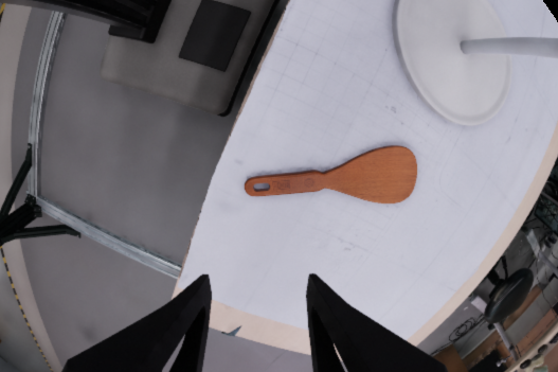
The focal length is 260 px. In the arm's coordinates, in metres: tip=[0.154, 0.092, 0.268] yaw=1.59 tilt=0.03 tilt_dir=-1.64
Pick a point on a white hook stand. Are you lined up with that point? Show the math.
White hook stand: pixel (449, 33)
Spot straight below the gripper: (266, 161)
Offset right in the image ≈ 0.230 m
Offset up in the image ≈ 0.184 m
Image right, in the arm's axes = (cos(yaw), sin(yaw)) = (cos(1.59), sin(1.59)) = (-0.019, 1.000)
Image up, in the arm's axes = (-sin(yaw), cos(yaw)) = (-1.000, -0.019)
Move = offset right · image right + offset up · image up = 0.230 · (-0.019, 1.000) + 0.184 · (-1.000, -0.019) = (-0.188, 0.227) m
Target = tip + move = (0.154, 0.092) + (-0.188, 0.227) = (-0.034, 0.319) m
Length of the move = √((-0.188)² + 0.227²) = 0.295 m
Lined up (within 0.02 m)? 0.295 ≥ 0.02, so no
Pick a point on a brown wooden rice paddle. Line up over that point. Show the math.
Brown wooden rice paddle: pixel (393, 170)
Spot straight below the gripper: (266, 161)
Offset right in the image ≈ 0.159 m
Offset up in the image ≈ -0.003 m
Image right, in the arm's axes = (cos(yaw), sin(yaw)) = (cos(1.59), sin(1.59)) = (-0.019, 1.000)
Image up, in the arm's axes = (-sin(yaw), cos(yaw)) = (-1.000, -0.019)
Move = offset right · image right + offset up · image up = 0.159 · (-0.019, 1.000) + (-0.003) · (-1.000, -0.019) = (0.000, 0.159) m
Target = tip + move = (0.154, 0.092) + (0.000, 0.159) = (0.154, 0.251) m
Length of the move = √(0.000² + 0.159²) = 0.159 m
Lined up already (within 0.02 m)? 0.159 ≥ 0.02, so no
